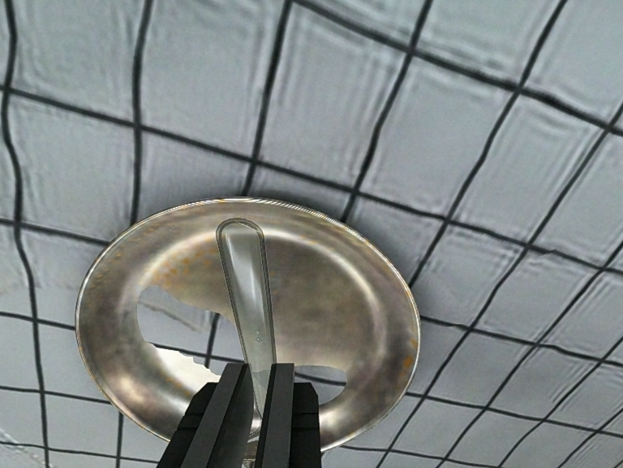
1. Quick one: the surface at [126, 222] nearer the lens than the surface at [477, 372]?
Yes
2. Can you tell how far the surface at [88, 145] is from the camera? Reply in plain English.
Looking through the camera, the surface at [88, 145] is about 9.2 centimetres away.
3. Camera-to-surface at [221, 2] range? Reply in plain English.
The z-distance from the camera to the surface at [221, 2] is 7.9 centimetres.
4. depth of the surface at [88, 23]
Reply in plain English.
From the viewpoint of this photo, the surface at [88, 23] is 7.9 centimetres away.
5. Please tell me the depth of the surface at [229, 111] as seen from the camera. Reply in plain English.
In camera coordinates, the surface at [229, 111] has a depth of 9.1 centimetres.
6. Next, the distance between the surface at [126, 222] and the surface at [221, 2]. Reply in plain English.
From the surface at [126, 222] to the surface at [221, 2] it is 8.0 centimetres.
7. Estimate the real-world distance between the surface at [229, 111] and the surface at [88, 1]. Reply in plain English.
The distance separating the surface at [229, 111] and the surface at [88, 1] is roughly 4.5 centimetres.
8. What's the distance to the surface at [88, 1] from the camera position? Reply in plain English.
The scene depth at the surface at [88, 1] is 7.8 centimetres.
